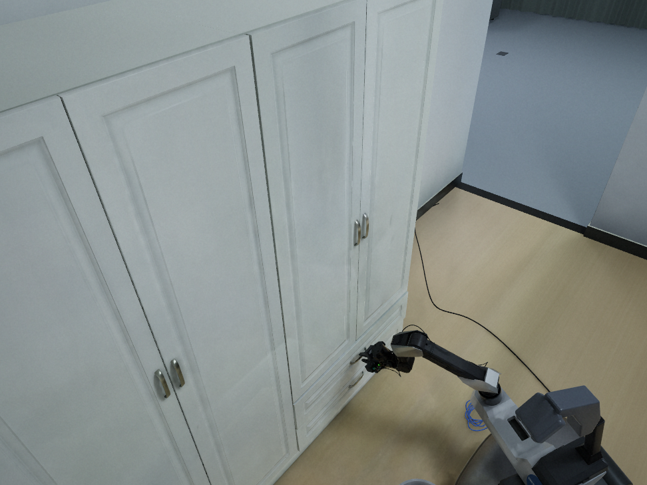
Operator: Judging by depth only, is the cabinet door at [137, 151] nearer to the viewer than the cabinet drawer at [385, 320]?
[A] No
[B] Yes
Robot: [B]
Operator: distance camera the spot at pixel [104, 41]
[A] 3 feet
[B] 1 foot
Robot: [A]
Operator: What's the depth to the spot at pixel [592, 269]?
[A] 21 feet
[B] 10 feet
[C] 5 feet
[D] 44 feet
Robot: [B]
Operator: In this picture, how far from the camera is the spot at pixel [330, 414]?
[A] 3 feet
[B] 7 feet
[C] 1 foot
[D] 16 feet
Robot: [B]
